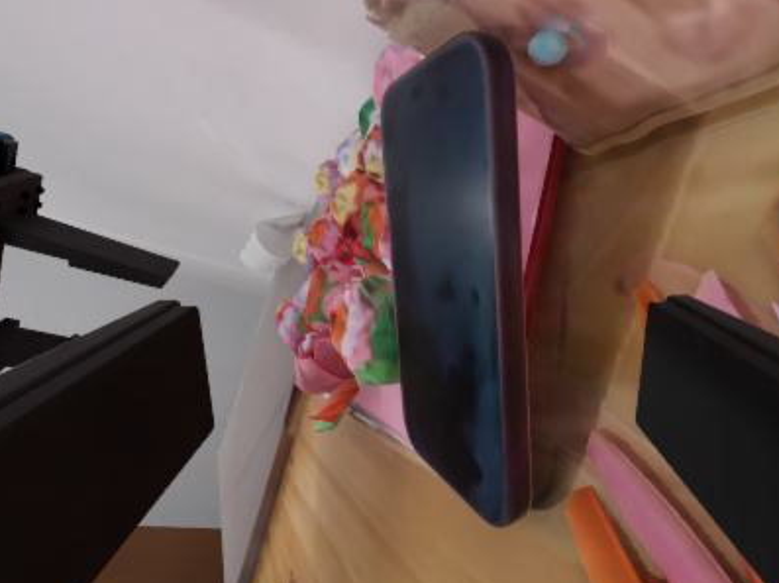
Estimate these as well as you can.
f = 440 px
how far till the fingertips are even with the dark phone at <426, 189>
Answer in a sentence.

To be level with the dark phone at <426, 189>, the gripper must still advance 84 millimeters.

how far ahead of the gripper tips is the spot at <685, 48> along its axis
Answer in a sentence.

The forward distance from the fingertips along the gripper's pointing direction to the spot at <685, 48> is 54 millimeters.

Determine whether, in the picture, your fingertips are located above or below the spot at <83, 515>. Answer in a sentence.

In the picture, the fingertips are above the spot at <83, 515>.

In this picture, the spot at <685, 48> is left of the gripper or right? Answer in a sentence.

To center on the spot at <685, 48>, the arm must translate right.

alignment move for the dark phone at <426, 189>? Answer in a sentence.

To point right at the dark phone at <426, 189>, I need to shift 1 millimeter right and 24 millimeters up.

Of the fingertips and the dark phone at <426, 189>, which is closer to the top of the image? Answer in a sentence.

The dark phone at <426, 189> is nearer the top of the image than the fingertips.

